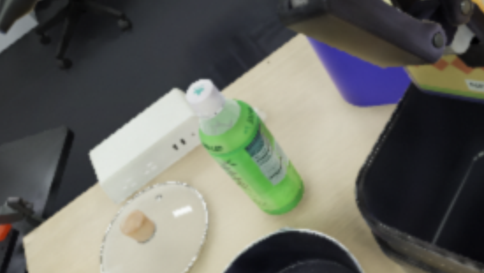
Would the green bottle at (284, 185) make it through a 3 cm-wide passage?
No.
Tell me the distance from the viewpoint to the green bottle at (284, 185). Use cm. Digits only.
54
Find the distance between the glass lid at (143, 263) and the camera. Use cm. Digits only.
59
